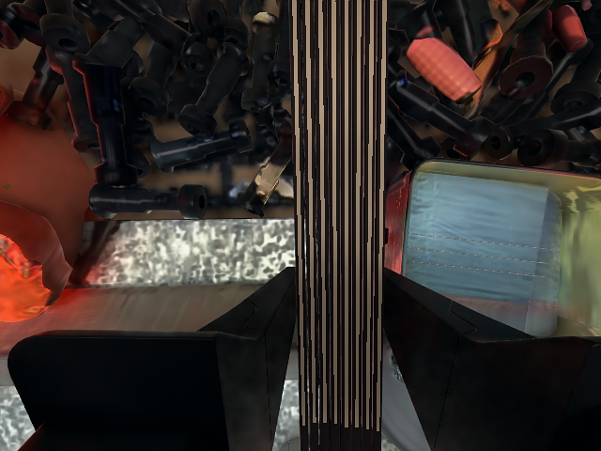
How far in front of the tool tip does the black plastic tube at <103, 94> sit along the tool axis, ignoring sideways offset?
7.4 centimeters
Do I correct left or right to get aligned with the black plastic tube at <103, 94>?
left
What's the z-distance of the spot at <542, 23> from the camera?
18.4 centimeters
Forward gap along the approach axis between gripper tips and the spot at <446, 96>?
10.9 centimeters
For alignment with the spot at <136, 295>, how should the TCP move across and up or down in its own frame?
13.3 centimeters to the left, then 5.2 centimeters down
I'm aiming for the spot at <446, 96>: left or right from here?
right
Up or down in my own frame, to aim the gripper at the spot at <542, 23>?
up
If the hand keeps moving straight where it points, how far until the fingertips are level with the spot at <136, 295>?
6.3 centimeters
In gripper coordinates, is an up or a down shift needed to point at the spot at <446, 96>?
up
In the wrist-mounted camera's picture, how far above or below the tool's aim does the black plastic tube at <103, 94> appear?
8.1 centimeters up
